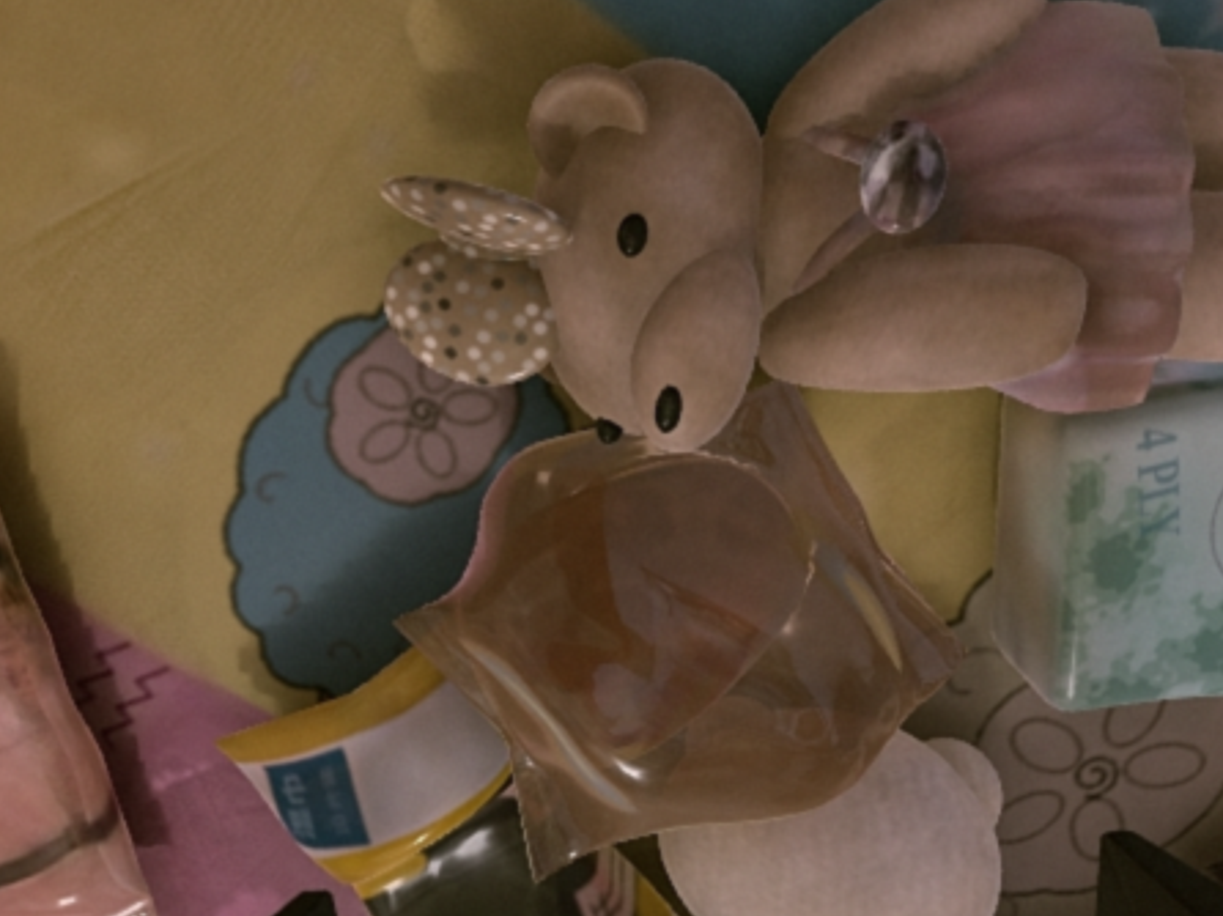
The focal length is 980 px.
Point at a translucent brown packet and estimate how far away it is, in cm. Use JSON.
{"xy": [645, 673], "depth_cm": 11.5}
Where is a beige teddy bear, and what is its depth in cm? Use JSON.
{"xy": [928, 229], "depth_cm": 12.8}
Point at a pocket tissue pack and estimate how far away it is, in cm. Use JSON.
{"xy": [1155, 505], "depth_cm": 14.4}
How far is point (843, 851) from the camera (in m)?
0.156
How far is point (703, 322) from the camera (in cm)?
12.1
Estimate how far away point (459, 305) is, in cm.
13.1
